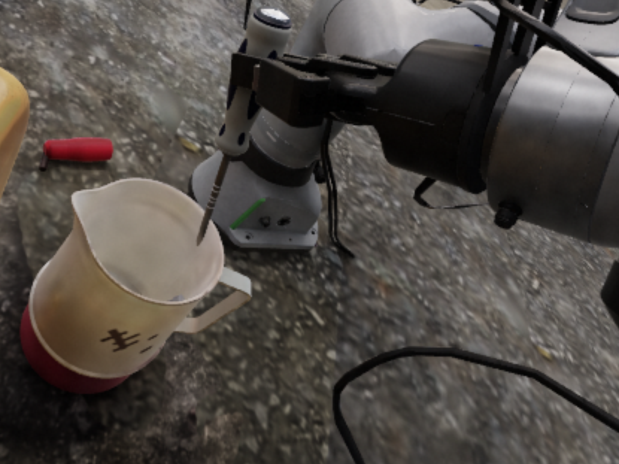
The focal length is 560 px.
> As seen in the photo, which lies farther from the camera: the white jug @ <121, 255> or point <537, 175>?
the white jug @ <121, 255>
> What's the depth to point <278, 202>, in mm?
roughly 781 millimeters
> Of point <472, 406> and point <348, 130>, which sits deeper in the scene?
point <348, 130>
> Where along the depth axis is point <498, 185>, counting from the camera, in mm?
roughly 270 millimeters
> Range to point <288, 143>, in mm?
roughly 707 millimeters
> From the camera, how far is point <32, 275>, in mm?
roughly 615 millimeters
